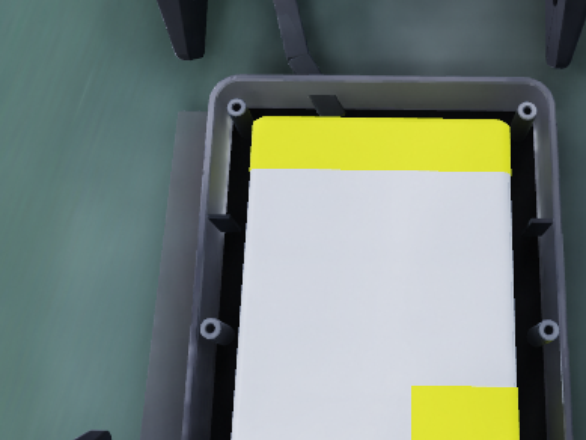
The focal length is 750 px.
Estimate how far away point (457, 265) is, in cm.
15.3
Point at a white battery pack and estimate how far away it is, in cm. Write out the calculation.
Position in the image: (416, 360)
Edge pixels: (235, 395), (518, 395)
Apparent size = 518 - 235 = 283 px
Actual size: about 5.5 cm
Distance from the camera = focal length * actual size / apparent size = 750 * 5.5 / 283 = 14.6 cm
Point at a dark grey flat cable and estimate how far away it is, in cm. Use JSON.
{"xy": [300, 65], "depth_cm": 18.3}
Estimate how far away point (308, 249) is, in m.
0.154
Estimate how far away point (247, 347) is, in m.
0.149
